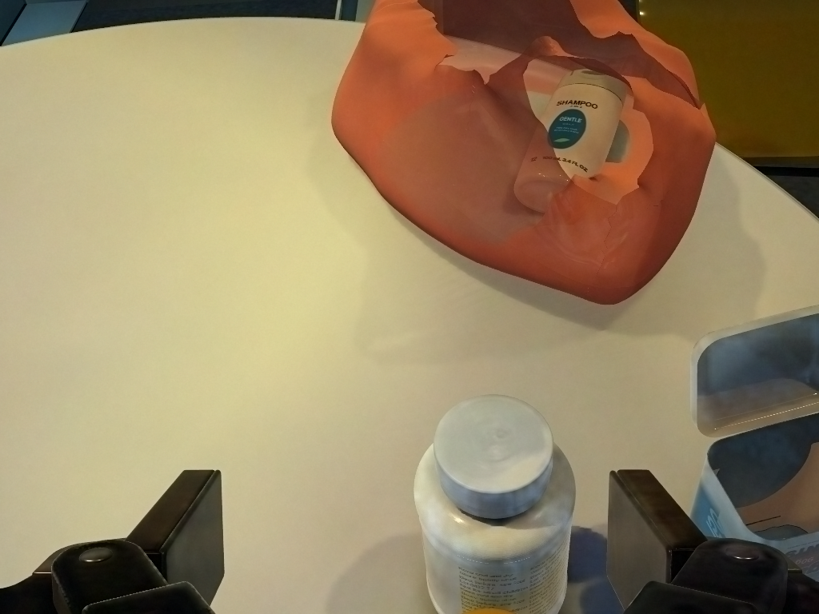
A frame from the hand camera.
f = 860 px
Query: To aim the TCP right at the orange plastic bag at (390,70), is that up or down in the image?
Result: Up.
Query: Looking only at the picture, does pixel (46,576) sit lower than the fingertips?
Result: Yes.
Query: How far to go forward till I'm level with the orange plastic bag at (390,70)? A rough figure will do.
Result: Around 0.30m.
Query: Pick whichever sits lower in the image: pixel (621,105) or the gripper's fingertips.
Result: The gripper's fingertips.
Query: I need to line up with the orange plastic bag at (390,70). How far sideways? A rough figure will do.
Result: Left: 0.01m.
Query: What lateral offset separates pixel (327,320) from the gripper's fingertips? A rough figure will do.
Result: Left: 0.04m.
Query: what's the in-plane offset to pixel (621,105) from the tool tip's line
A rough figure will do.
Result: Right: 0.13m, up: 0.11m.
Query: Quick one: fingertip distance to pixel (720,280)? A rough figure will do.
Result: Around 0.33m.
